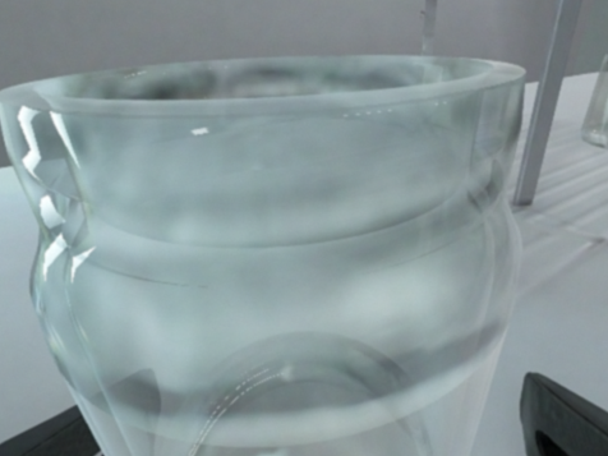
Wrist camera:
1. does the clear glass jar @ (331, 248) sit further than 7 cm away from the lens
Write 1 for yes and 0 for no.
0
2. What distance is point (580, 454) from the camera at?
6.6 cm
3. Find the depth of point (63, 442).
6.7 cm
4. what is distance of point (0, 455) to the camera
6.1 cm
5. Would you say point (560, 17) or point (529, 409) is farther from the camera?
Point (560, 17)
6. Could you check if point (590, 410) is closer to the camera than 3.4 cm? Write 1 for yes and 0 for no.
0
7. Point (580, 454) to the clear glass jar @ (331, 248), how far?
7.4 cm
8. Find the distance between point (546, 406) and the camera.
7.6 cm
